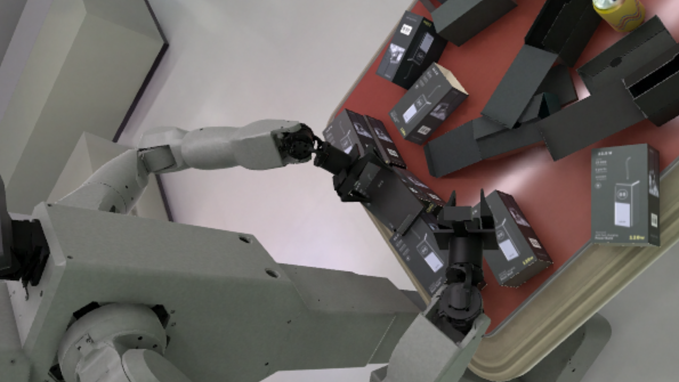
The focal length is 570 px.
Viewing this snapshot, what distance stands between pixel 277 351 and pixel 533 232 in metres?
0.586

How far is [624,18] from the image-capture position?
1093 millimetres

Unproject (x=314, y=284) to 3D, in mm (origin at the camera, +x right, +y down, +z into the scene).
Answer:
(-55, 207, 1265)

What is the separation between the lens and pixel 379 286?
1.434 meters

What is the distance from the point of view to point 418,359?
2.937 ft

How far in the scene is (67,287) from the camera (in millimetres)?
815

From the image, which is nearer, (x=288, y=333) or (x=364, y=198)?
(x=288, y=333)

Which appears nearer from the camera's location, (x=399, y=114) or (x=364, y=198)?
(x=364, y=198)

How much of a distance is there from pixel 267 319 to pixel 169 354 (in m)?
0.187

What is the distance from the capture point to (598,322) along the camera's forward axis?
1715 millimetres

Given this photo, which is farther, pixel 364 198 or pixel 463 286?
pixel 364 198

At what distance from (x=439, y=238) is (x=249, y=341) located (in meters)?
0.411

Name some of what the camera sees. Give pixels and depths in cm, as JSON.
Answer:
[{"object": "open black box", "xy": [562, 14], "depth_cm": 112.8}, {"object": "long black box", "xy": [476, 148], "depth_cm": 127.2}, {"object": "plain black box", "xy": [462, 26], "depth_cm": 137.8}]

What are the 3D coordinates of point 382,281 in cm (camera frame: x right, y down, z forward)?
(11.3, 23.4, 148.2)

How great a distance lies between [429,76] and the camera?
1.407 m

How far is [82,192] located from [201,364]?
17.16 inches

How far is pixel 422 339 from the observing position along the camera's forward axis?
90.0 cm

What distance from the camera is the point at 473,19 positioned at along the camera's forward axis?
136.2 centimetres
